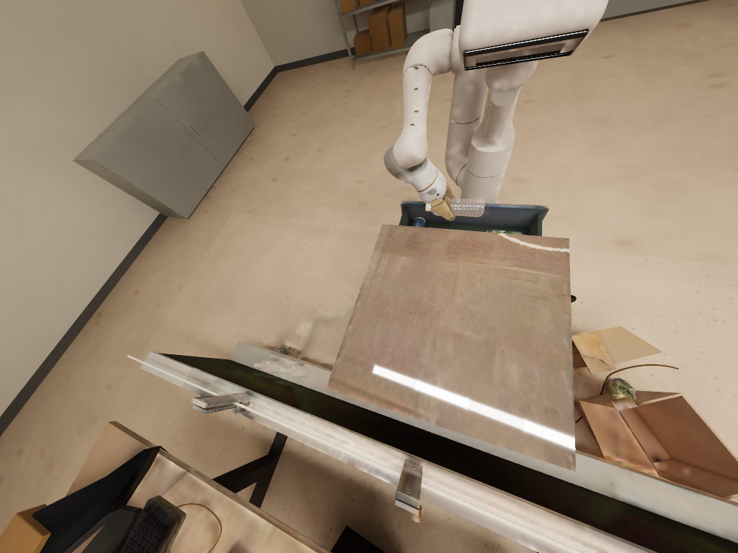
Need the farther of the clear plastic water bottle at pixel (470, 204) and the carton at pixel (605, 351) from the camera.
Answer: the carton
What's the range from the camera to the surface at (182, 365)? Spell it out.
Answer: eight hundred ninety-five millimetres
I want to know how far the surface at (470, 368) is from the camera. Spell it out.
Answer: five hundred seventy-six millimetres
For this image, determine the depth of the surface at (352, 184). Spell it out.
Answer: two thousand two hundred ten millimetres
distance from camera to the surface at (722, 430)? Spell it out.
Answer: nine hundred twenty-two millimetres
